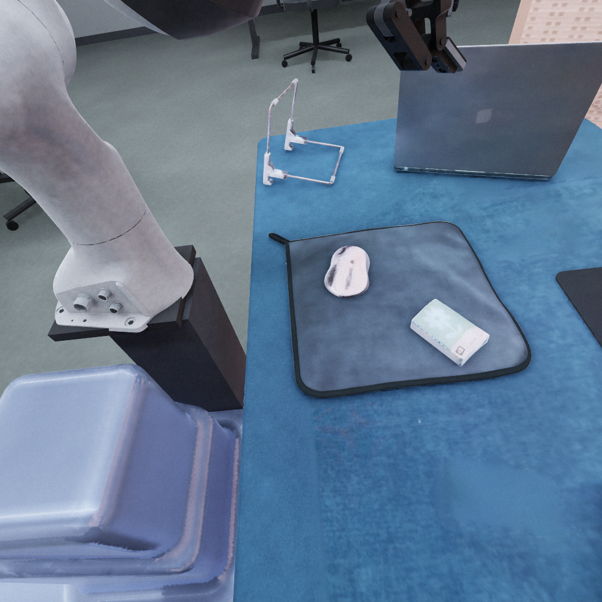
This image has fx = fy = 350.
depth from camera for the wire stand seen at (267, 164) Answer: 714 mm.
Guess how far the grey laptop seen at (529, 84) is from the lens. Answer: 541 mm.
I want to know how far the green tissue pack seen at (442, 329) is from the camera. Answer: 454 mm.
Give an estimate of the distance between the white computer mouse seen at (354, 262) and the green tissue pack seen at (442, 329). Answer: 157 mm.
